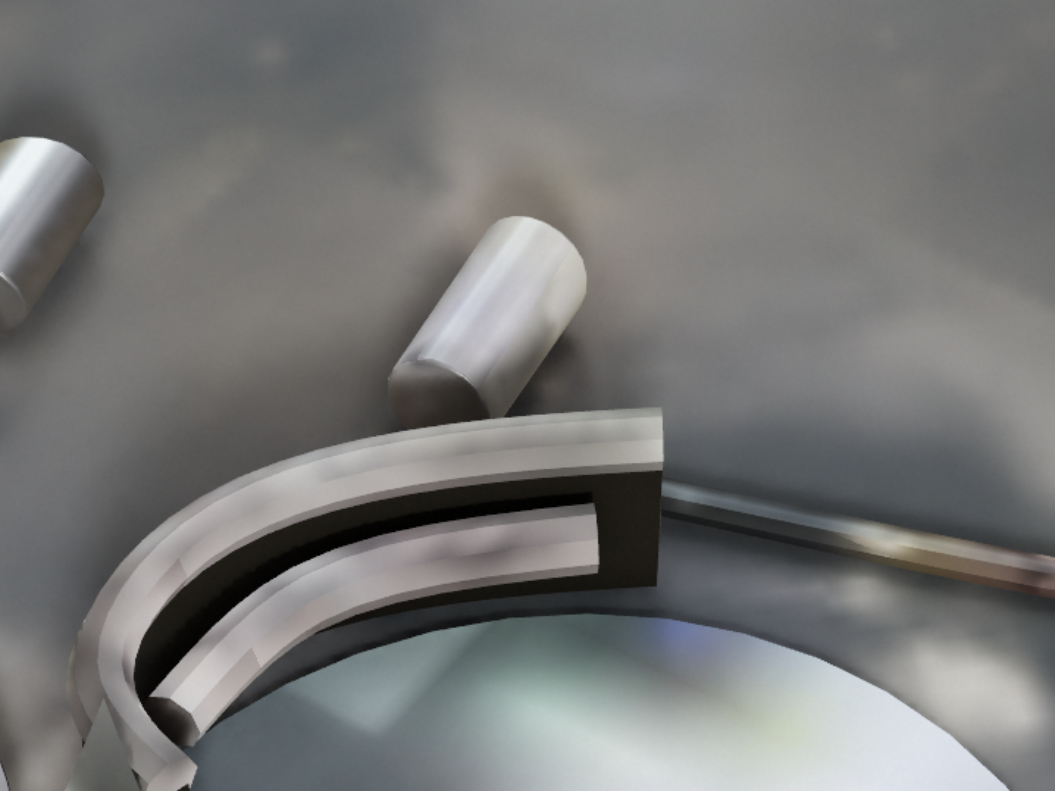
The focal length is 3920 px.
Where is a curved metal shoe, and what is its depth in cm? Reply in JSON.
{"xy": [426, 521], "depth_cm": 56.6}
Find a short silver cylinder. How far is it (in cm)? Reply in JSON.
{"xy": [504, 331], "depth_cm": 59.5}
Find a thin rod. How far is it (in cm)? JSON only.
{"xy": [788, 521], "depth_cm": 57.5}
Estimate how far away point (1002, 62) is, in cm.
65.0
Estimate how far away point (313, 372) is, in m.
0.62
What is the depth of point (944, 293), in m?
0.61
